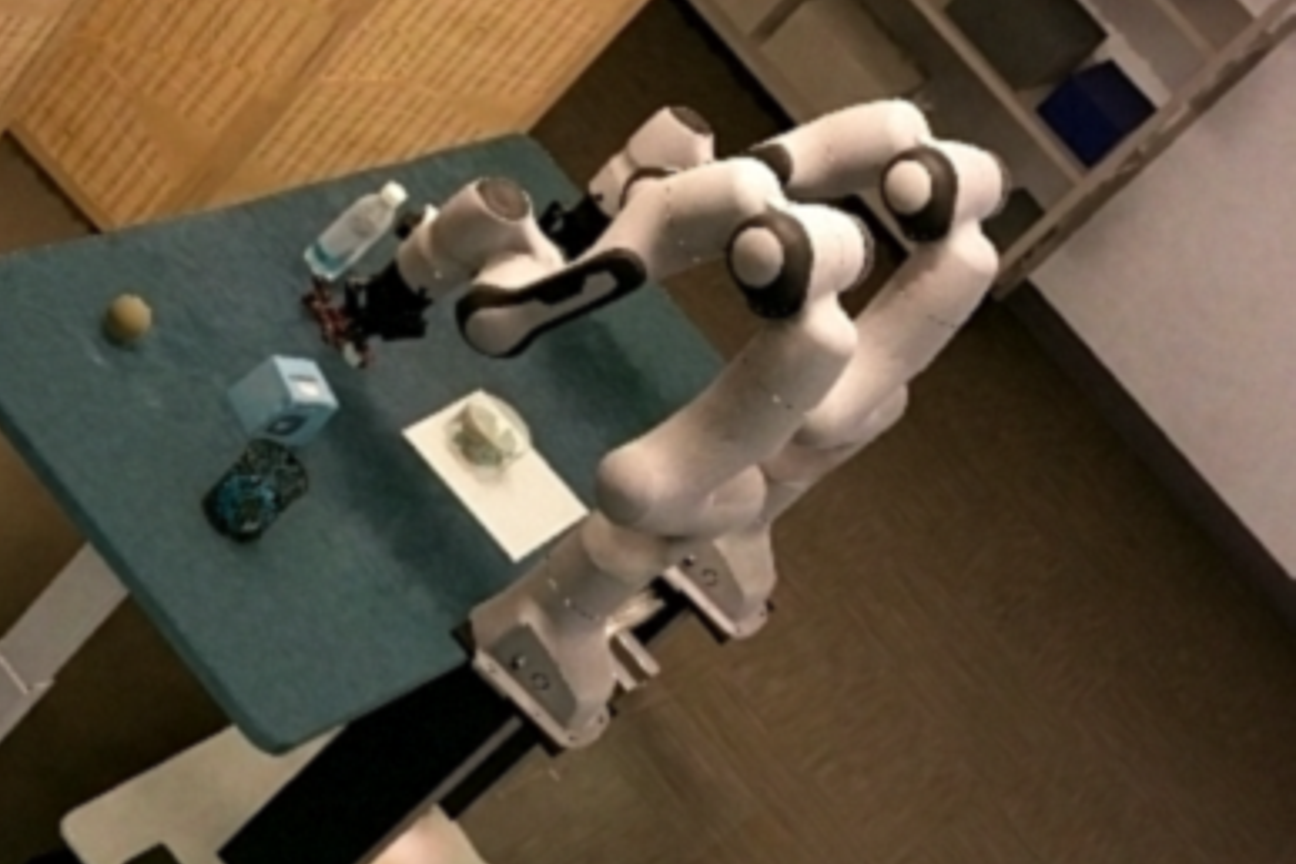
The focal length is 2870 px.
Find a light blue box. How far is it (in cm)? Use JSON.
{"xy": [289, 390], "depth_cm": 354.2}
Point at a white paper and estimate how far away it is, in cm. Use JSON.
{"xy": [530, 493], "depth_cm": 389.5}
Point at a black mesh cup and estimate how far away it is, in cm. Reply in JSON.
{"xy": [212, 517], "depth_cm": 341.9}
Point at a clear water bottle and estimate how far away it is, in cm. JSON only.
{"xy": [339, 239], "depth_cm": 386.0}
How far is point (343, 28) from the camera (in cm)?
466.9
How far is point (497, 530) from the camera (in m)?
3.79
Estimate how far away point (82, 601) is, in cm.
353.7
